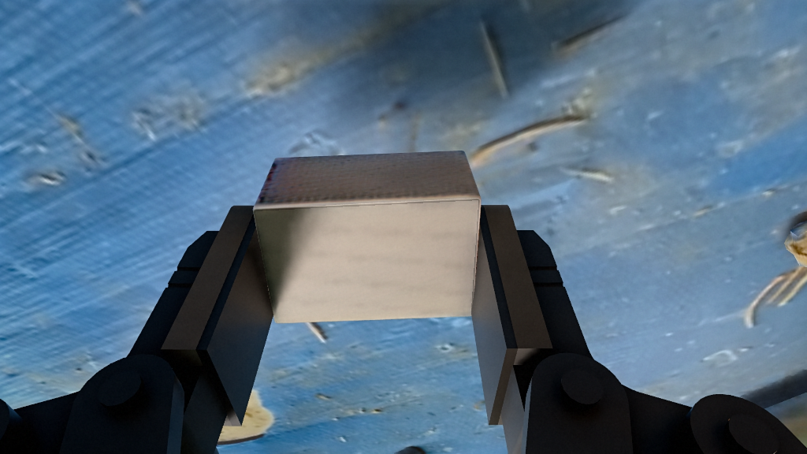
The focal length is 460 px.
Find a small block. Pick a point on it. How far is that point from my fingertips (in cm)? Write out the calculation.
Where the fingertips would meet: pixel (372, 253), depth ~ 9.7 cm
Small block: pixel (330, 221), depth ~ 8.3 cm
Forward = object depth - fingertip depth = 8.3 - 9.7 = -1.4 cm
Right of the fingertips ~ -0.7 cm
Down from the fingertips ~ -0.7 cm
Distance = sqrt(forward**2 + right**2 + down**2) = sqrt((-1.4)**2 + (-0.7)**2 + (-0.7)**2) = 1.7 cm
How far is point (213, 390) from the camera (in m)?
0.07
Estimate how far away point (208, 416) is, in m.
0.07
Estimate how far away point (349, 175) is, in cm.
8.9
